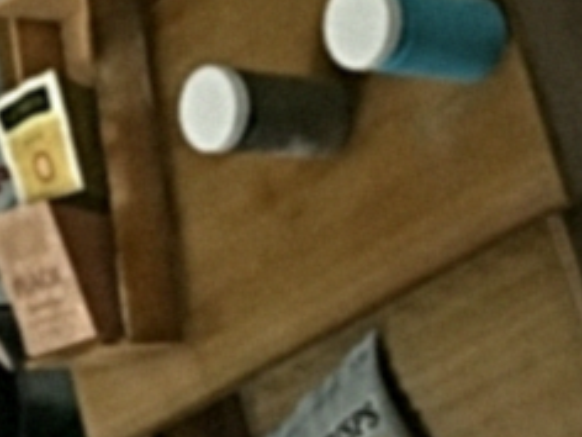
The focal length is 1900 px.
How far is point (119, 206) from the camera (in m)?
1.069
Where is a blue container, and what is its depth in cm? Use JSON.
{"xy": [474, 35], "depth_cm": 90.7}
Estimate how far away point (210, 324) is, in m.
1.069
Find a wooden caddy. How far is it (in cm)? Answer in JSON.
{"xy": [92, 23], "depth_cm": 108.1}
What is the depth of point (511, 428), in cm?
105.6
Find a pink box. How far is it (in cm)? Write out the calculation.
Position in the image: (38, 275)
Endpoints: (2, 285), (115, 262)
Apparent size = √((115 - 2)² + (285 - 262)²) = 115 px
Actual size ≈ 6.6 cm
Depth = focal length × actual size / apparent size = 1900 × 6.6 / 115 = 109.0 cm
